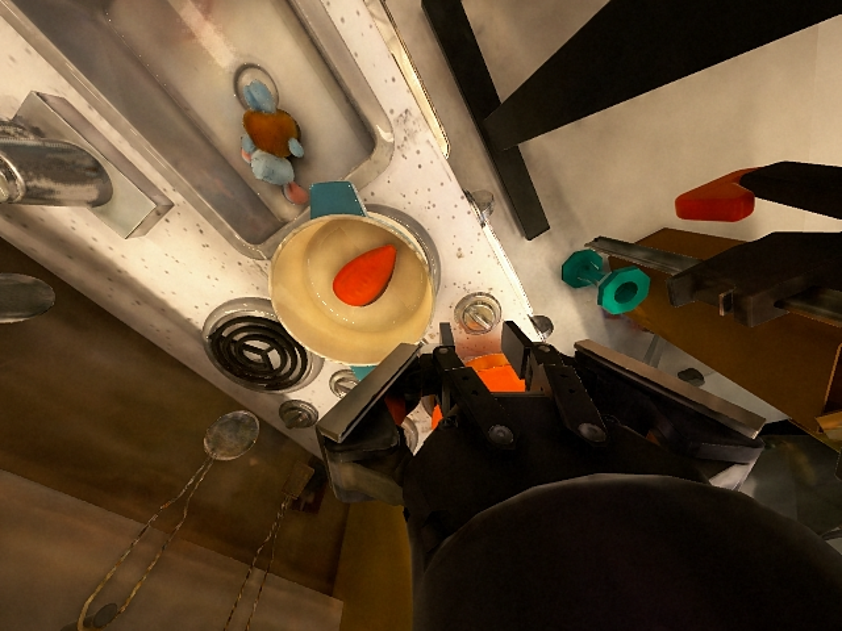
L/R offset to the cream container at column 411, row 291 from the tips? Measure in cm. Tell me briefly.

4.8 cm to the left.

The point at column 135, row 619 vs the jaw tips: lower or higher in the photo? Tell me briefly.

In the photo, the point at column 135, row 619 appears lower than the jaw tips.

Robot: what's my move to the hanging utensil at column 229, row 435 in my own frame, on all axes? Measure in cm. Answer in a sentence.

I'd say 23.6 cm to the left, 13.7 cm down and 3.5 cm forward.

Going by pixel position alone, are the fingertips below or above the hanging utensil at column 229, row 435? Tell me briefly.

In the picture, the fingertips are above the hanging utensil at column 229, row 435.

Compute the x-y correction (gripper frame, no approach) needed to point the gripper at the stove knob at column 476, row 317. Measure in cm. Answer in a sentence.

The gripper should go 2.1 cm to the right and 2.5 cm down.

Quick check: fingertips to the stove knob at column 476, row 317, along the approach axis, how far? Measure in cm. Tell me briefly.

Approximately 9.0 cm.

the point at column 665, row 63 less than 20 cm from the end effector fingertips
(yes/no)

no

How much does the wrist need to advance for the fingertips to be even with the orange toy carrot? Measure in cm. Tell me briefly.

That'd be 6.3 cm.

